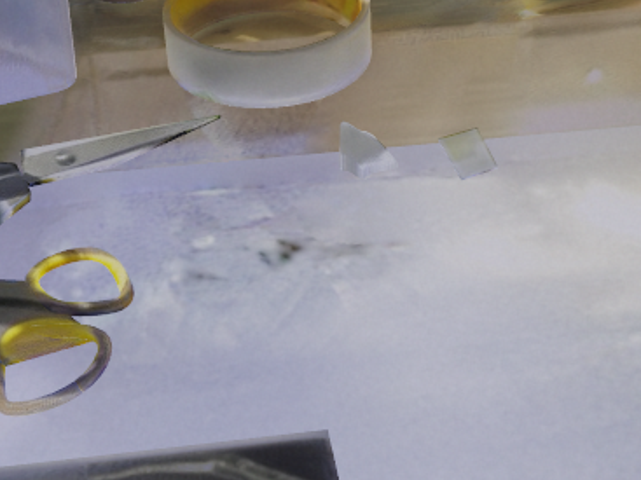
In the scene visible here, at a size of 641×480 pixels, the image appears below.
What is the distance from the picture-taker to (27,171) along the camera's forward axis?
0.534 metres

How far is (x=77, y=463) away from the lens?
43.1cm

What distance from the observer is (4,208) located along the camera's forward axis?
0.524m

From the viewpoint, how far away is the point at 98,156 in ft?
1.777

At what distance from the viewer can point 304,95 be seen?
0.589 m

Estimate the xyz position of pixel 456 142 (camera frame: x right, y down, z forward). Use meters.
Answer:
(0.051, -0.037, 0.564)

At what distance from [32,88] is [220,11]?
0.098 metres

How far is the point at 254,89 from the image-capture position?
584 mm

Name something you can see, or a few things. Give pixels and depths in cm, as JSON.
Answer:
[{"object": "yellow handled scissors", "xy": [35, 329], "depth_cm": 46.3}, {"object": "yellow lined tape roll", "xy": [317, 79], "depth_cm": 58.7}, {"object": "small whitish scrap", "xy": [355, 152], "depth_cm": 54.9}]

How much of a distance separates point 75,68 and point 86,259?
139mm

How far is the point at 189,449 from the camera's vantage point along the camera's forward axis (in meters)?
0.436

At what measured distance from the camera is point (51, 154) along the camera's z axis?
0.540m

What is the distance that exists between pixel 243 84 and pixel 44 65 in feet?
0.262

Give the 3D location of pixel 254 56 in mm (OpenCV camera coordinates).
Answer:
(-26, -71, 576)
